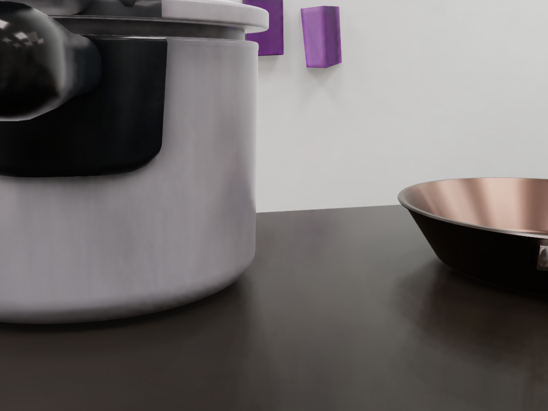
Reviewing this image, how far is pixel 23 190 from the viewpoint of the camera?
0.615 ft

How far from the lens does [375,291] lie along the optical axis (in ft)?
0.786

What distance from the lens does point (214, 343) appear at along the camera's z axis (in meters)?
0.193

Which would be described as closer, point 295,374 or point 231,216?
point 295,374

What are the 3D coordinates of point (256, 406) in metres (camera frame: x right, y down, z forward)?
(-0.004, 0.044, 0.158)

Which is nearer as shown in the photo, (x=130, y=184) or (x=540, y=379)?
(x=540, y=379)

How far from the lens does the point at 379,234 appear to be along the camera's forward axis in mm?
319

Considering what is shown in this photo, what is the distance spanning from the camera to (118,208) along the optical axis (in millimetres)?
194

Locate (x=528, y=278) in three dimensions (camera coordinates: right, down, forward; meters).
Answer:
(0.082, 0.023, 0.228)

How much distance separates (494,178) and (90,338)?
20.3cm

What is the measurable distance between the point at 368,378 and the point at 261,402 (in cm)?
2.9

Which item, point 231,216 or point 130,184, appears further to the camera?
point 231,216

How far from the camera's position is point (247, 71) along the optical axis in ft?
0.726

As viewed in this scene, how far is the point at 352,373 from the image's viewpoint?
0.575ft

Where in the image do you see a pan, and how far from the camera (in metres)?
[479, 245], 0.231 metres

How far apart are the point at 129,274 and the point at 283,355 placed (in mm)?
49

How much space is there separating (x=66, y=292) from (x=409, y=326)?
9.8cm

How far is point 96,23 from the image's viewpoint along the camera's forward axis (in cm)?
18.5
